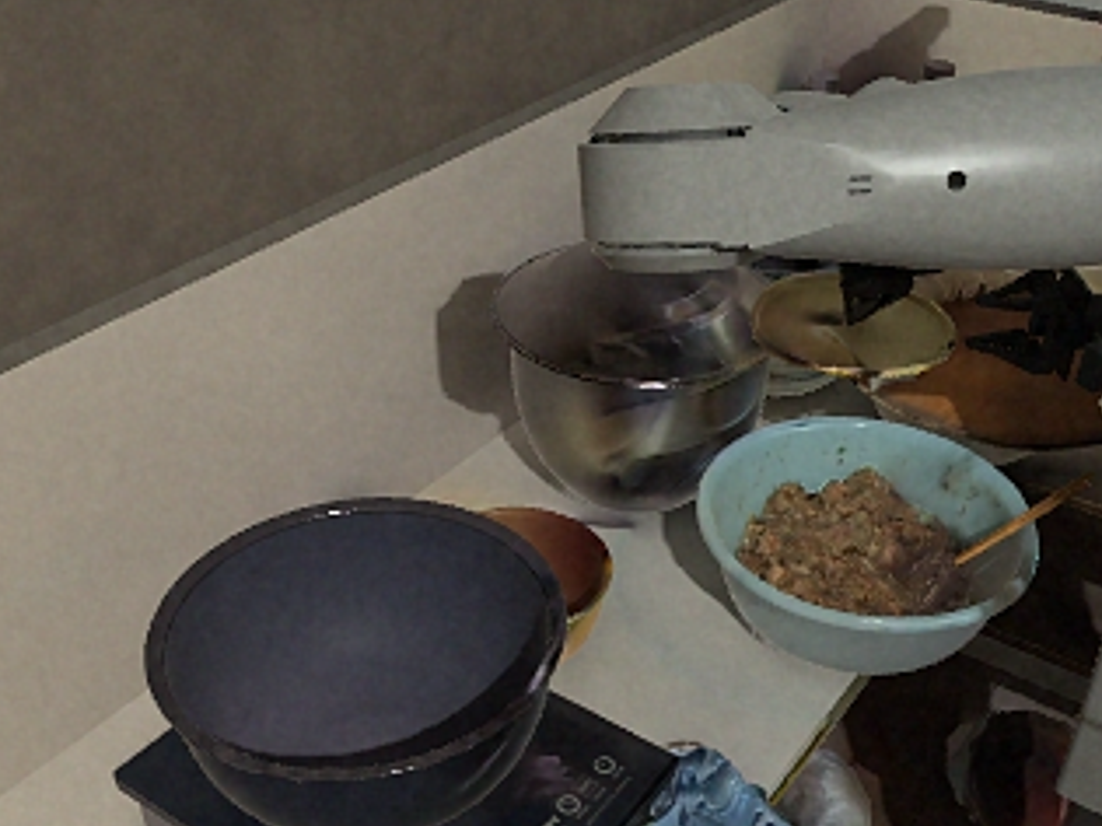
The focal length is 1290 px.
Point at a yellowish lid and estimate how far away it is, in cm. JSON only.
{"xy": [802, 316], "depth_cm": 131.4}
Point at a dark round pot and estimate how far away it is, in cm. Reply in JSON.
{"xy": [302, 715], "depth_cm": 113.9}
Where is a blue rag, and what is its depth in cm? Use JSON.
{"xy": [680, 820], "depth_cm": 112.6}
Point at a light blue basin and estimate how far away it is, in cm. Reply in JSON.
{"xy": [795, 446], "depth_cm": 147.5}
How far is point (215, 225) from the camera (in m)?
1.159
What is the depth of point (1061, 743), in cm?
214.2
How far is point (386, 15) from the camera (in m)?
1.244
